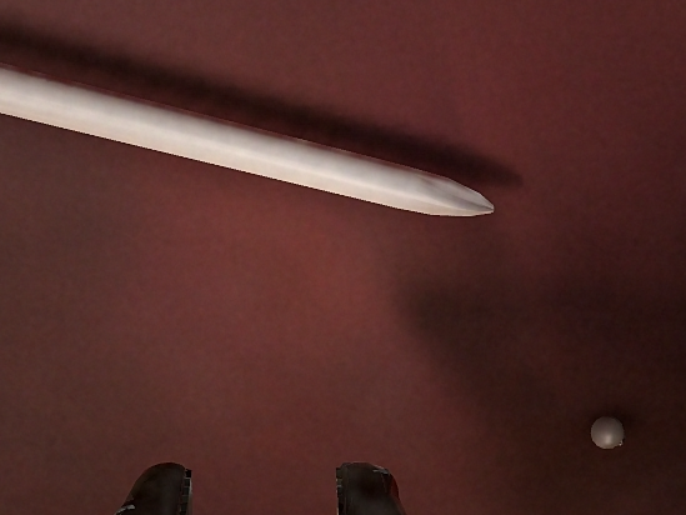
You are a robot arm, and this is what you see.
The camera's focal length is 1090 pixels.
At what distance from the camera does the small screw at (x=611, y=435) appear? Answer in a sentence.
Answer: Looking through the camera, the small screw at (x=611, y=435) is about 18.1 cm away.
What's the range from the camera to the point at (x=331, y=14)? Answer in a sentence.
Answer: The camera sees the point at (x=331, y=14) at a depth of 12.0 cm.
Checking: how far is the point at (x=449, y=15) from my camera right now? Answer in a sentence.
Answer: Along the camera's viewing axis, the point at (x=449, y=15) is 12.2 cm out.
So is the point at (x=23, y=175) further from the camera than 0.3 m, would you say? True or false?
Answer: false
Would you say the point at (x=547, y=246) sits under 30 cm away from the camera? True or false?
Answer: true
